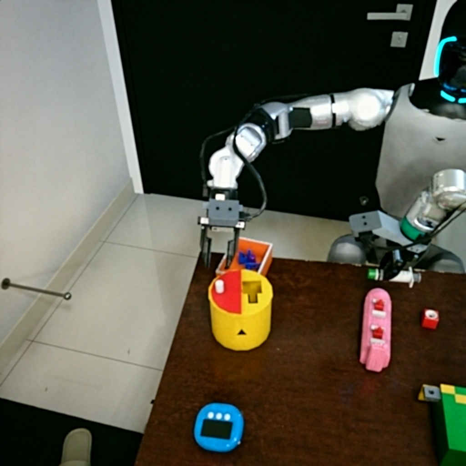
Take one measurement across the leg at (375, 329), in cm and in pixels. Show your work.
Actual size: about 5.1 cm
Endpoints: (362, 328), (390, 331)
Apparent size = sqrt((390 - 362)^2 + (331 - 328)^2) = 28 px
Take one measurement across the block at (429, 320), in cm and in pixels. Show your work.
Actual size: about 3.4 cm
Endpoints: (428, 327), (431, 310)
Apparent size = sqrt((431 - 428)^2 + (327 - 310)^2) = 17 px
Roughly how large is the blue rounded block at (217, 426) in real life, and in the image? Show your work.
Actual size: about 7.6 cm
Endpoints: (195, 424), (242, 430)
Apparent size = sqrt((242 - 195)^2 + (430 - 424)^2) = 47 px
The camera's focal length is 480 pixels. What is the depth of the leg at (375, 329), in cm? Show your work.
Distance from the camera = focal length * actual size / apparent size = 480 * 5.1 / 28 = 87.4 cm
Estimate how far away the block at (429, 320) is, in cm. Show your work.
Distance from the camera = focal length * actual size / apparent size = 480 * 3.4 / 17 = 96.0 cm
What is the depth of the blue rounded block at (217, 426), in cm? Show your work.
Distance from the camera = focal length * actual size / apparent size = 480 * 7.6 / 47 = 77.6 cm
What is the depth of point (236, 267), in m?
1.075
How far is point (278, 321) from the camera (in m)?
0.962
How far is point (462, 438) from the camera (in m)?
0.714
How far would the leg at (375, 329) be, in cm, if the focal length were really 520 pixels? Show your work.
Distance from the camera = focal length * actual size / apparent size = 520 * 5.1 / 28 = 94.7 cm
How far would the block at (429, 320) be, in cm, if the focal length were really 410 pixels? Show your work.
Distance from the camera = focal length * actual size / apparent size = 410 * 3.4 / 17 = 82.0 cm
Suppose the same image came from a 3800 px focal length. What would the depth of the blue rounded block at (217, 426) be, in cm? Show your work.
Distance from the camera = focal length * actual size / apparent size = 3800 * 7.6 / 47 = 614.5 cm
